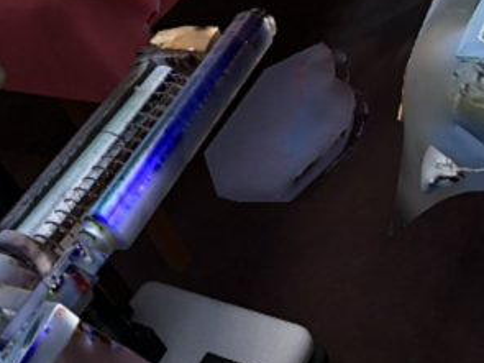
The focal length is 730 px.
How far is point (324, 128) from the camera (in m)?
2.00
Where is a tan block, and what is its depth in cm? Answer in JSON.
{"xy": [194, 38], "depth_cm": 77.1}
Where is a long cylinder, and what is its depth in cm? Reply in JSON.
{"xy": [115, 229], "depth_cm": 52.7}
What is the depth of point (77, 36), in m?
1.20
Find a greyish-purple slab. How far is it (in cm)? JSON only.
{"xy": [266, 125], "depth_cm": 201.9}
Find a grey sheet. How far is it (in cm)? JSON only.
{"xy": [453, 119], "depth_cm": 99.9}
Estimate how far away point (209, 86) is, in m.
0.60
